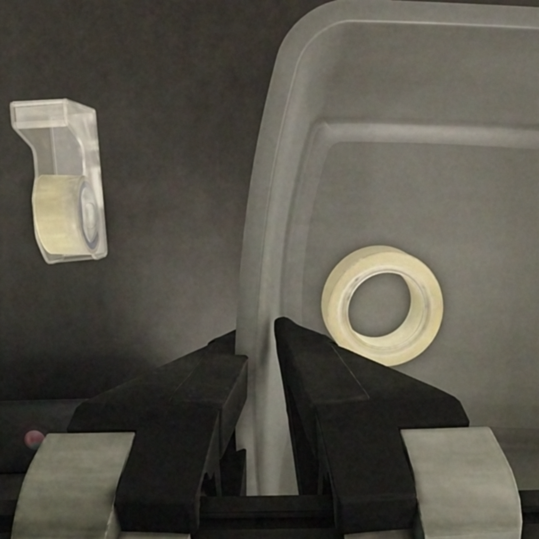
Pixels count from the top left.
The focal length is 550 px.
how far in front of the tool tip is the tape dispenser at [53, 147], along the approach
Tell me briefly.

5.6 inches forward.

Tell me which way, left or right, the TCP should go for the tape dispenser at [53, 147]. Tell me briefly.

The tape dispenser at [53, 147]? left.

In the wrist image, what vertical offset does the tape dispenser at [53, 147] have from the end effector's pointing axis? Tell me briefly.

A correction of 0.9 inches up.

